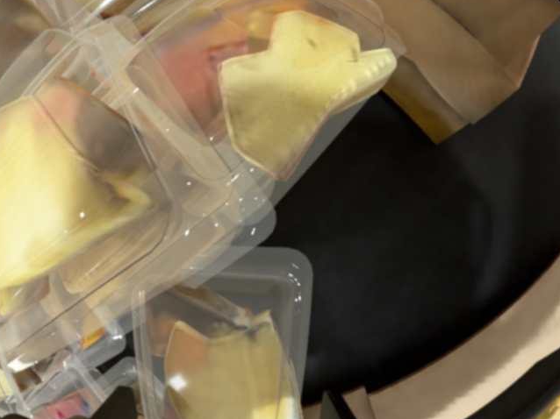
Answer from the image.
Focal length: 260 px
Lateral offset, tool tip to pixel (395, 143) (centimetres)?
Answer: right: 10.3 centimetres
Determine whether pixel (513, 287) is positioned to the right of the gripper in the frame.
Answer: yes
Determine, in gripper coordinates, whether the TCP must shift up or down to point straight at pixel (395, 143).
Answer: up
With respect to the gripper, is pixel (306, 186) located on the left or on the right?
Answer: right
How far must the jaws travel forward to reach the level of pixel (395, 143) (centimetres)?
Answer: 2.5 centimetres
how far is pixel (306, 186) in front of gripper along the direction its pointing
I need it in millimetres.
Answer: 36 millimetres
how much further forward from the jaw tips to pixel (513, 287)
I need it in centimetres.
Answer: 0.7 centimetres
